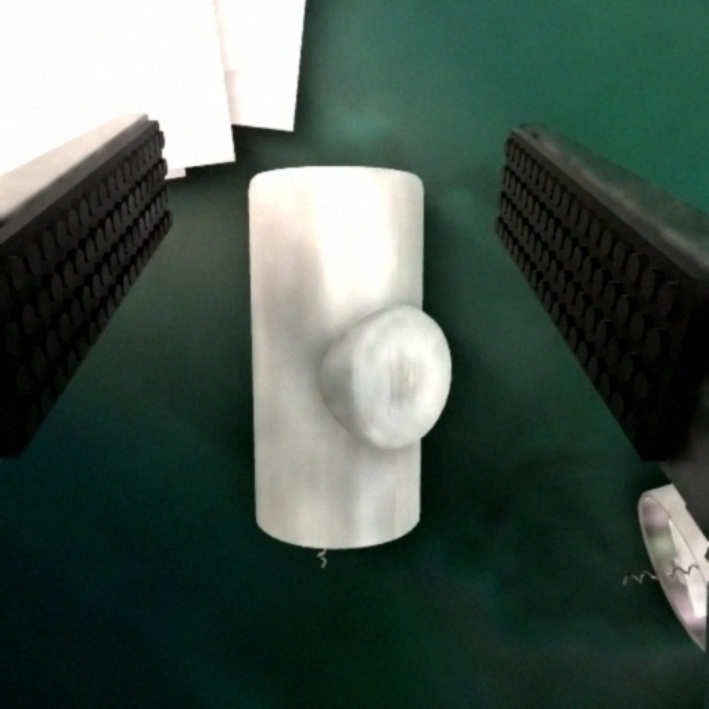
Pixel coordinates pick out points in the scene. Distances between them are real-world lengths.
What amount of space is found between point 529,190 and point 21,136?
0.433 feet

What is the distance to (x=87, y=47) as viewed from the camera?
0.555 ft

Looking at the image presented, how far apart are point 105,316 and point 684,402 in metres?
0.071

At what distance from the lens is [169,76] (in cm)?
17.0

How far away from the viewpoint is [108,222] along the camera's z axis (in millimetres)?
91

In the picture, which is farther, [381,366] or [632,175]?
[381,366]

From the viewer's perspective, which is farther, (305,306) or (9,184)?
(305,306)

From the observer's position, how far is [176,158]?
6.82 inches

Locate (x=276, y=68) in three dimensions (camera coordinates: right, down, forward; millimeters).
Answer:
(-21, -76, 180)

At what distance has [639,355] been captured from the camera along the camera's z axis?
7.1 centimetres

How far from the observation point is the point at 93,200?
8.5 centimetres

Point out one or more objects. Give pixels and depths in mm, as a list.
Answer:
- white tube (345, 234): 156 mm

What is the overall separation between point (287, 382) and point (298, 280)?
2.5 centimetres

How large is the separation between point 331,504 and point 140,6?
13.1 centimetres

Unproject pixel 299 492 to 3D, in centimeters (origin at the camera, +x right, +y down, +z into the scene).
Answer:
(-1.3, 3.4, 16.7)

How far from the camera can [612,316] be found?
0.078 metres

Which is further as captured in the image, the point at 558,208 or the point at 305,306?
the point at 305,306

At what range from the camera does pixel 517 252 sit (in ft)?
0.376
